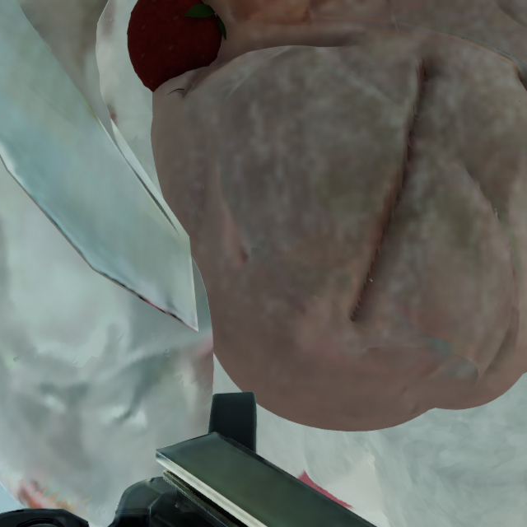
How far is point (65, 25) from where the fingertips are in cm? Round it.
=> Roughly 13 cm.
Is the arm lined up on the strawberry, give or take 3.7 cm?
=> No
Need to know: does aligning with point (16, 506) require a leftward move of the jaws?
=> Yes
How far from the camera would you say the strawberry is in cm? Round it.
=> 32 cm from the camera.
i need the depth for point (16, 506)
Use cm. Round it.
=> The camera is 55 cm from point (16, 506).
